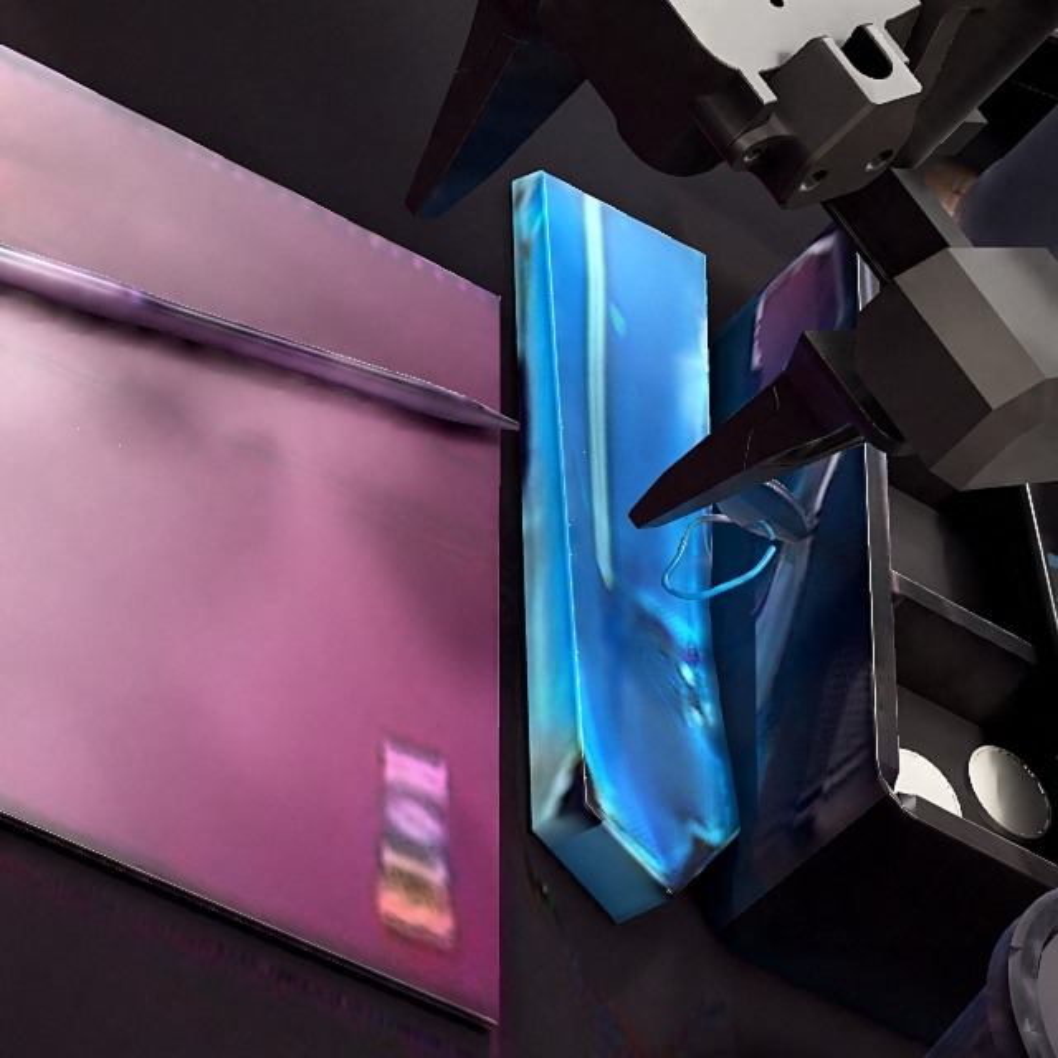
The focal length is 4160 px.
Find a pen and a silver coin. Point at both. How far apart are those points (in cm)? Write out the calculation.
Pen: at (271, 352), depth ≈ 90.8 cm
Silver coin: at (1002, 781), depth ≈ 92.7 cm
Difference across the image ≈ 18.7 cm
Depth difference = 92.7 - 90.8 = 1.9 cm
Straight-line distance = √(difference across the image² + depth difference²) = √(18.7² + 1.9²) = 18.8 cm
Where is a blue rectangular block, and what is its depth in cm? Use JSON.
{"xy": [587, 305], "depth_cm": 99.7}
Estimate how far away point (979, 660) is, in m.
0.925
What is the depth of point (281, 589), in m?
0.876
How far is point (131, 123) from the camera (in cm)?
93.4
